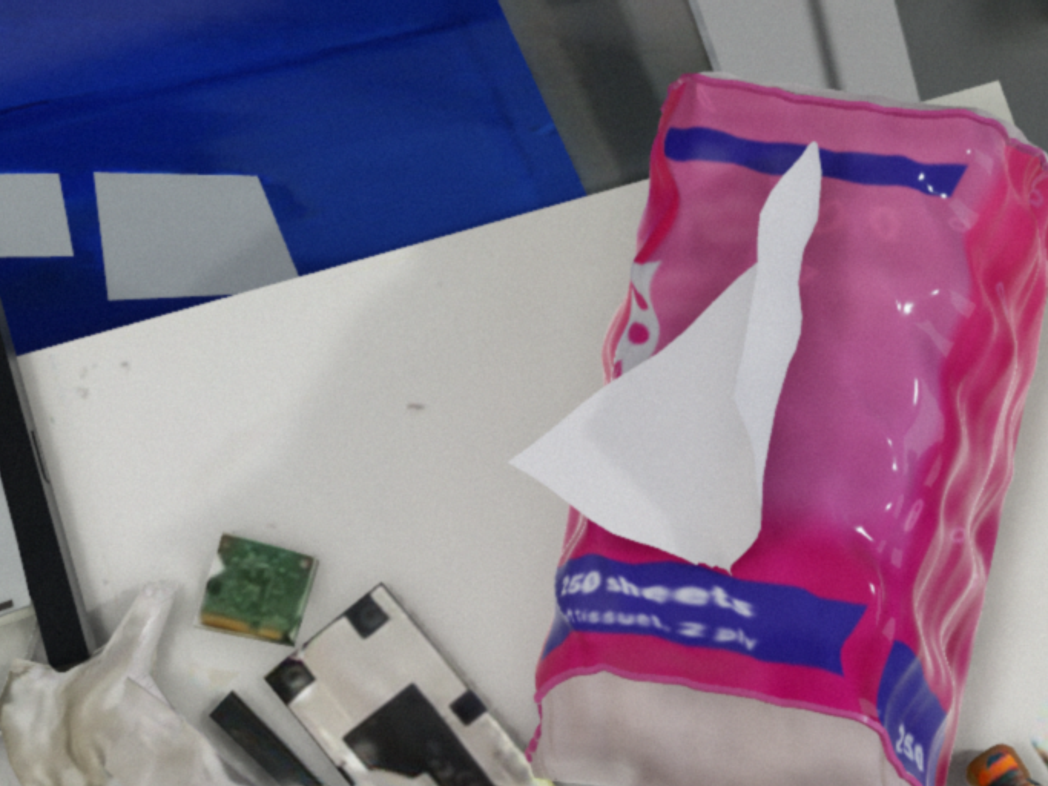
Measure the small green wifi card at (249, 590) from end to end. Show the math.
Real size ≈ 2.9 cm
Edge pixels: (207, 578), (306, 607)
Apparent size = sqrt((306 - 207)^2 + (607 - 578)^2) = 103 px
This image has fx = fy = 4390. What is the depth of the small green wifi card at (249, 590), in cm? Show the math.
Distance = focal length * real size / apparent size = 4390 * 2.9 / 103 = 123.6 cm
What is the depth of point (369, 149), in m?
1.246
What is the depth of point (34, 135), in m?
1.193
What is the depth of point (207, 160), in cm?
123.1
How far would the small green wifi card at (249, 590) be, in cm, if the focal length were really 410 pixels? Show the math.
Distance = focal length * real size / apparent size = 410 * 2.9 / 103 = 11.5 cm
